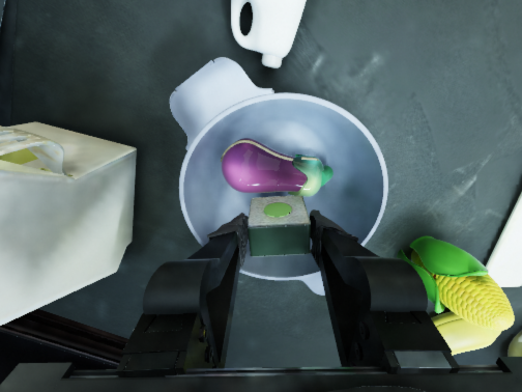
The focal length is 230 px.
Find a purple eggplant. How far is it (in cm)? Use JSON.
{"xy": [262, 171], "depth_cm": 14.7}
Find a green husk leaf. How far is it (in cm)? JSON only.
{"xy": [431, 253], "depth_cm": 18.5}
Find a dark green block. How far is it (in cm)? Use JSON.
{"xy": [292, 233], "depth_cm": 13.4}
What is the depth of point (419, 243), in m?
0.204
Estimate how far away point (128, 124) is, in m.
0.171
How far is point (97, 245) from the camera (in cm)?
15.6
